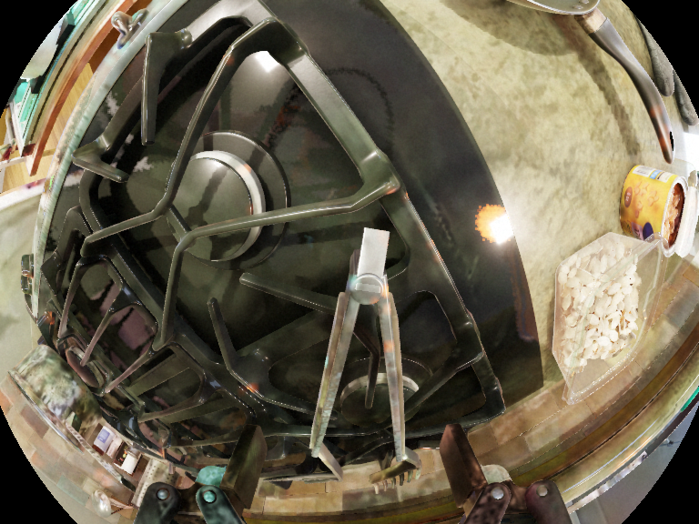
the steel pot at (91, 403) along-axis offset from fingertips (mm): 62
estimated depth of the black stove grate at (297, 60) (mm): 110
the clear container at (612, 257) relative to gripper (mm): 222 right, 77 up and 45 forward
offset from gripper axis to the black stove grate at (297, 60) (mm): 30 left and 187 up
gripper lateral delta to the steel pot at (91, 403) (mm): 388 left
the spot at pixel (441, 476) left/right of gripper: right
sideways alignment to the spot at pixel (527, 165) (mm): 134 right
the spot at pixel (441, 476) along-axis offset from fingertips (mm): 99
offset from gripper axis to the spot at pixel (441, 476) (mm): 131 right and 256 down
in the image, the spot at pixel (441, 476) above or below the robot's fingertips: below
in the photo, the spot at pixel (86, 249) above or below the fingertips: above
